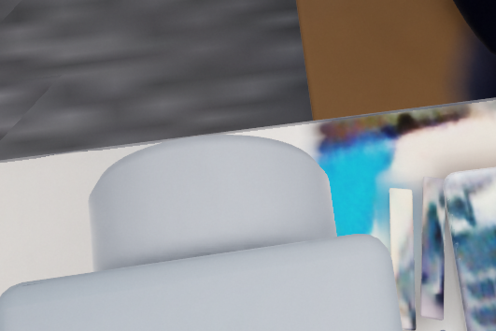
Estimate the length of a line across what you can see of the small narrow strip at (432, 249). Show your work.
Physical size ≈ 7.3 cm
Endpoints: (432, 318), (433, 177)
Size in the image = √((433 - 432)² + (318 - 177)²) = 141 px
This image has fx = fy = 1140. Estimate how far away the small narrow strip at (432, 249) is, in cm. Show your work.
Distance from the camera = focal length × physical size / size in the image = 1140 × 7.3 / 141 = 59.0 cm
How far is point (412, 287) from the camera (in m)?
0.557
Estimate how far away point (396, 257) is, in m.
0.562
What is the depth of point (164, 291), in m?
0.312
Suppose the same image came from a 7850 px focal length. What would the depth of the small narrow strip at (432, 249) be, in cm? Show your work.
Distance from the camera = focal length × physical size / size in the image = 7850 × 7.3 / 141 = 406.4 cm
